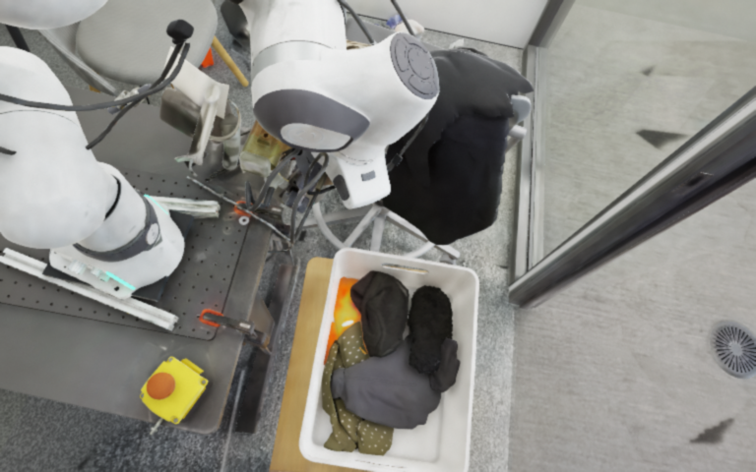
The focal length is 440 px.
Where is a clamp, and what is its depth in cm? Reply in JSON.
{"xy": [250, 332], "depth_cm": 77.9}
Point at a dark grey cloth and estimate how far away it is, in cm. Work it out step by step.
Position in the image: (366, 385)
Edge pixels: (350, 411), (458, 359)
Span in pixels = sqrt((458 - 350)^2 + (411 - 359)^2) = 120 px
Actual span: about 23.5 cm
Distance from the camera = focal length * actual span / span in pixels = 440 * 23.5 / 120 = 86.2 cm
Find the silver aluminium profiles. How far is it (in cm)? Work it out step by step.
Position in the image: (18, 263)
Edge pixels: (4, 255), (174, 323)
Span in pixels = sqrt((174 - 4)^2 + (323 - 255)^2) = 183 px
Actual span: about 33.2 cm
Distance from the camera = focal length * actual span / span in pixels = 440 * 33.2 / 183 = 79.8 cm
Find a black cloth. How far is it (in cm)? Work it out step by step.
Position in the image: (382, 307)
Edge pixels: (372, 270), (395, 349)
Span in pixels = sqrt((395 - 372)^2 + (349 - 270)^2) = 82 px
Actual span: about 17.3 cm
Distance from the camera = focal length * actual span / span in pixels = 440 * 17.3 / 82 = 92.8 cm
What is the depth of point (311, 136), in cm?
43.0
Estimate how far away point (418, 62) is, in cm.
42.4
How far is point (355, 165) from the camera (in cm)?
52.9
